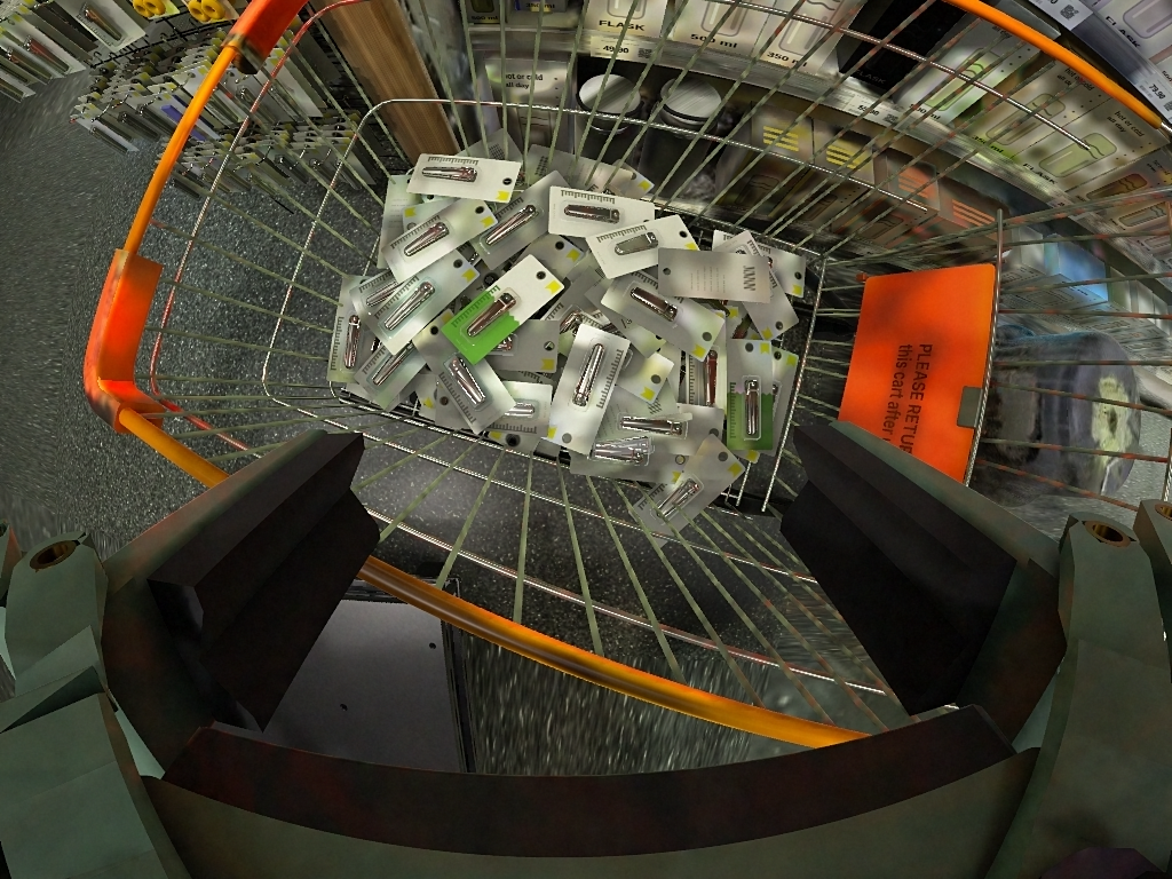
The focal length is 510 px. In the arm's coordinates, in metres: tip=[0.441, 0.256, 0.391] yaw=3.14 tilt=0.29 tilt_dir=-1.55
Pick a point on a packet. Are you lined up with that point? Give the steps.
Packet: pixel (458, 379)
Going straight down, the gripper lands at: (577, 431)
Gap right in the image ≈ -0.115 m
Gap up in the image ≈ 0.053 m
Image right, in the arm's axes = (cos(yaw), sin(yaw)) = (cos(3.14), sin(3.14)) = (-1.000, 0.002)
Image up, in the arm's axes = (-sin(yaw), cos(yaw)) = (-0.002, -1.000)
Move = gap right · image right + gap up · image up = -0.115 · (-1.000, 0.002) + 0.053 · (-0.002, -1.000) = (0.115, -0.053) m
New position = tip + move = (0.441, 0.256) + (0.115, -0.053) = (0.556, 0.203) m
Distance to move = √(0.115² + (-0.053)²) = 0.127 m
Lined up (within 0.02 m)? 0.127 ≥ 0.02, so no
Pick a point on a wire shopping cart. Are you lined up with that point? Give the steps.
Wire shopping cart: pixel (932, 371)
Going straight down, the gripper lands at: (577, 431)
Gap right in the image ≈ 0.312 m
Gap up in the image ≈ 0.050 m
Image right, in the arm's axes = (cos(yaw), sin(yaw)) = (cos(3.14), sin(3.14)) = (-1.000, 0.002)
Image up, in the arm's axes = (-sin(yaw), cos(yaw)) = (-0.002, -1.000)
Move = gap right · image right + gap up · image up = 0.312 · (-1.000, 0.002) + 0.050 · (-0.002, -1.000) = (-0.312, -0.049) m
New position = tip + move = (0.441, 0.256) + (-0.312, -0.049) = (0.129, 0.207) m
Distance to move = √((-0.312)² + (-0.049)²) = 0.316 m
Lined up (within 0.02 m)? 0.316 ≥ 0.02, so no
